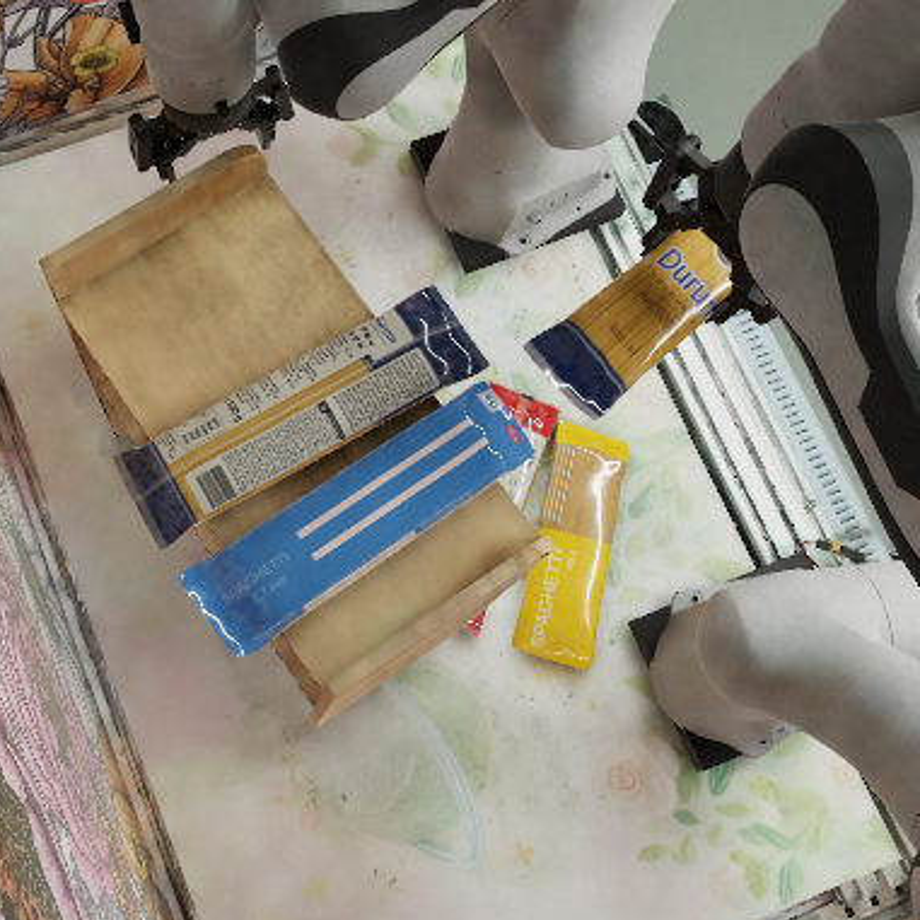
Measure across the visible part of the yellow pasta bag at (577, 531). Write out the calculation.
Real size ≈ 26.1 cm
Edges: (550, 658), (599, 434)
Size in pixels = √((599 − 550)² + (658 − 434)²) = 229 px
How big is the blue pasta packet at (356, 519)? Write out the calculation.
Real size ≈ 28.0 cm
Edges: (206, 620), (513, 415)
Size in pixels = √((513 − 206)² + (620 − 415)²) = 369 px
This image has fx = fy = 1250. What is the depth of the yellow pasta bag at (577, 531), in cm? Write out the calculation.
Distance = focal length × real size / size in pixels = 1250 × 26.1 / 229 = 142.5 cm
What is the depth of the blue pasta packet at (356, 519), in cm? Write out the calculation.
Distance = focal length × real size / size in pixels = 1250 × 28.0 / 369 = 94.9 cm
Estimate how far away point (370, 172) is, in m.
1.50
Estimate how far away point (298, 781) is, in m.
1.32
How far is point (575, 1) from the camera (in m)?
1.07
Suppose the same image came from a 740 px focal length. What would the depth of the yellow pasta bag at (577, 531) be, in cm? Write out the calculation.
Distance = focal length × real size / size in pixels = 740 × 26.1 / 229 = 84.3 cm
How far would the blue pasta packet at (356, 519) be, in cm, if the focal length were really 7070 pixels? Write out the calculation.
Distance = focal length × real size / size in pixels = 7070 × 28.0 / 369 = 536.5 cm
